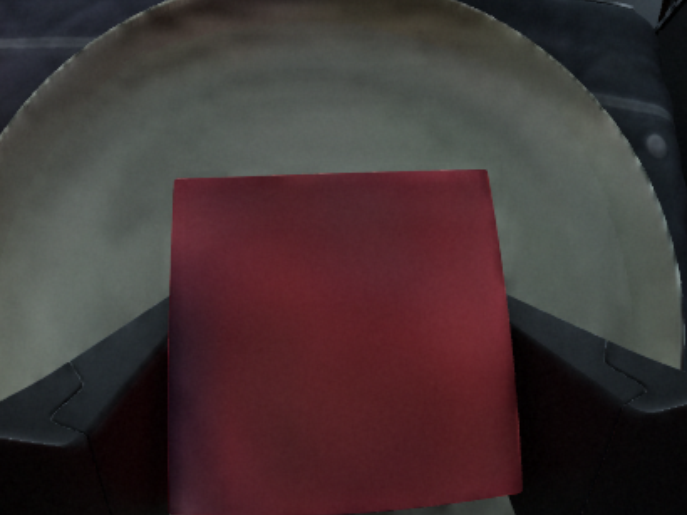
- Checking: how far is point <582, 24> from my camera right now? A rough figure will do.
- ~20 centimeters
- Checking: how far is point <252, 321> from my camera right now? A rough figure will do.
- ~8 centimeters
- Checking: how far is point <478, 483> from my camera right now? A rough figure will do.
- ~8 centimeters
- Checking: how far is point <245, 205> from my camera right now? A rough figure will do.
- ~9 centimeters
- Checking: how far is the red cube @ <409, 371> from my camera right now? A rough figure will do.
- ~8 centimeters
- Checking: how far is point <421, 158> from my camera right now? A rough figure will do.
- ~18 centimeters
